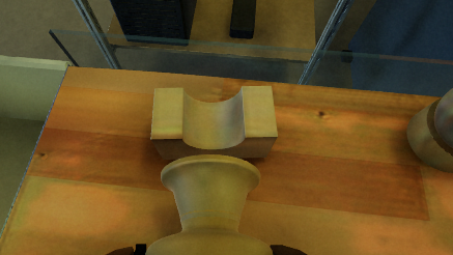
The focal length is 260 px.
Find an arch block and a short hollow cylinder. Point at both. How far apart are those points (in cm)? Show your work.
Arch block: at (233, 119), depth: about 13.5 cm
Short hollow cylinder: at (422, 135), depth: about 14.0 cm
Gap in the image plane: about 10.4 cm
Depth gap = 14.0 - 13.5 = 0.5 cm
Distance = sqrt(gap in the image plane^2 + depth gap^2) = sqrt(10.4^2 + 0.5^2) = 10.4 cm
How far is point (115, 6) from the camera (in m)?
0.56
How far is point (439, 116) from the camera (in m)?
0.13
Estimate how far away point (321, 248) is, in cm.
13.0
